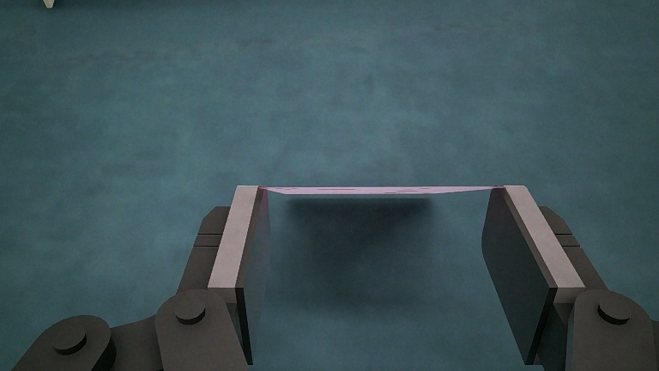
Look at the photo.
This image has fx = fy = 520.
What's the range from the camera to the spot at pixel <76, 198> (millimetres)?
200 millimetres
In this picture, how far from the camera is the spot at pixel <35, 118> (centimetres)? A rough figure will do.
22 centimetres
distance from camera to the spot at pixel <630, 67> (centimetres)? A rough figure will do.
24 centimetres
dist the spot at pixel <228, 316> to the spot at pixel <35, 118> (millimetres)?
179 millimetres
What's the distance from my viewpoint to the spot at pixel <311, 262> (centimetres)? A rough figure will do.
19 centimetres
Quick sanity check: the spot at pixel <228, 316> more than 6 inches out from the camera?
no
